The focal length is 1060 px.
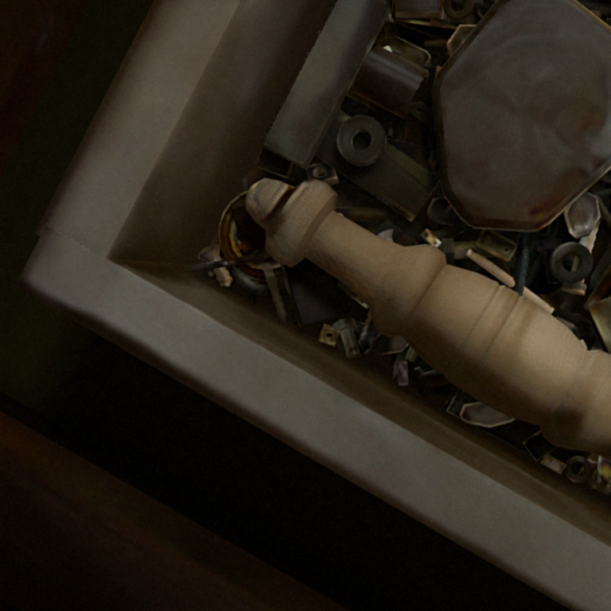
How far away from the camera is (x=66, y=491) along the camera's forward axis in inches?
13.86

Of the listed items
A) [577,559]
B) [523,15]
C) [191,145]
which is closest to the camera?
[577,559]

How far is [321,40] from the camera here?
0.983 feet

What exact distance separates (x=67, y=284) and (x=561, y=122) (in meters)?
0.14

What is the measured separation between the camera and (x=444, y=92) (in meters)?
0.29

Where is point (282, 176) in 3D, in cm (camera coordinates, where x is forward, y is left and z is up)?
(31.3, 0.7, 3.8)

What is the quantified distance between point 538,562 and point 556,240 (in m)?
0.10

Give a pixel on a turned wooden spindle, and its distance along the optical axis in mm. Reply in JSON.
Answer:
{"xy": [523, 344], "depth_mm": 270}

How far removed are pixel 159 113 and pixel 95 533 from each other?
162mm

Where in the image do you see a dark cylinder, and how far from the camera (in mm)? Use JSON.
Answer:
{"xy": [403, 82], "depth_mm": 291}

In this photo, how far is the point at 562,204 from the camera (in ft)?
0.94

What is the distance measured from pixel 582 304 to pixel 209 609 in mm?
154

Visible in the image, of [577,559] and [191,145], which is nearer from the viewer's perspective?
[577,559]

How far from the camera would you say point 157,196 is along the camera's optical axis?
0.26m

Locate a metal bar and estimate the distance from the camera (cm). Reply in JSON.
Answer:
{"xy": [318, 82], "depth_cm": 30.0}

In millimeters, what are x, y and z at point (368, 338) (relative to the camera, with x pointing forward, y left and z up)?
(305, -18, -9)

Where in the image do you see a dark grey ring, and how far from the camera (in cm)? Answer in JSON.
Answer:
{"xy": [349, 129], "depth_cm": 30.1}

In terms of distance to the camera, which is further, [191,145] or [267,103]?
[267,103]

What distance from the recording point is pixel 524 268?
0.30 metres

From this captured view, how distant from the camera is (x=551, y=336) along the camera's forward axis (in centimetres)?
27.2

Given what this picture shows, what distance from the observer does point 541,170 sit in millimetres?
288
